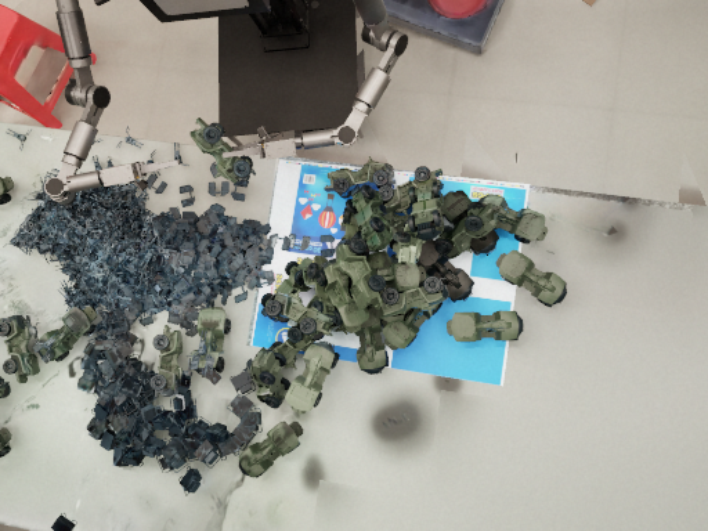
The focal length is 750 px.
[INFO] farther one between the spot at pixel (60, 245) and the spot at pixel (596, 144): the spot at pixel (596, 144)
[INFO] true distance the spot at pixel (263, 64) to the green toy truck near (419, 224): 1.09 m
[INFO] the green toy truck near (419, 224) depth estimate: 1.90 m
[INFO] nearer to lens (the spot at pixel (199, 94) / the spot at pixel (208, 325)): the spot at pixel (208, 325)
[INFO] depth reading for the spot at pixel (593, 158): 2.75 m
